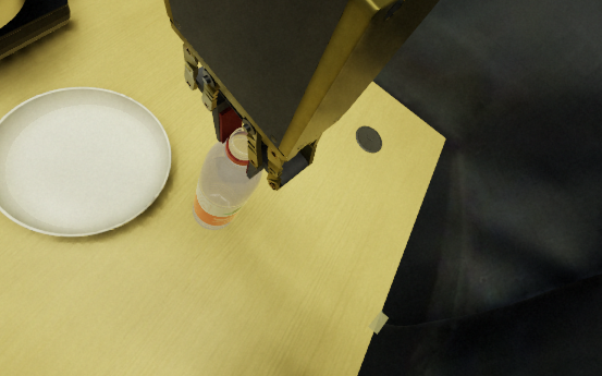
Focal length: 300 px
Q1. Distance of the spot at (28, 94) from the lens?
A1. The spot at (28, 94) is at a depth of 38.9 cm.

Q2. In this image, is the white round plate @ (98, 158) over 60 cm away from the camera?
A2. No.

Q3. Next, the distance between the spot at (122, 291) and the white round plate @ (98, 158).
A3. The distance from the spot at (122, 291) to the white round plate @ (98, 158) is 18.3 cm.

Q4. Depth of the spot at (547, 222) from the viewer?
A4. The camera sees the spot at (547, 222) at a depth of 80.2 cm.

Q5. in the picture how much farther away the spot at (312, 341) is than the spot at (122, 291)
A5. In this image, the spot at (312, 341) is behind the spot at (122, 291) by roughly 7.6 cm.

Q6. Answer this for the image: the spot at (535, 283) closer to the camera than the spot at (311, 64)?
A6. No.

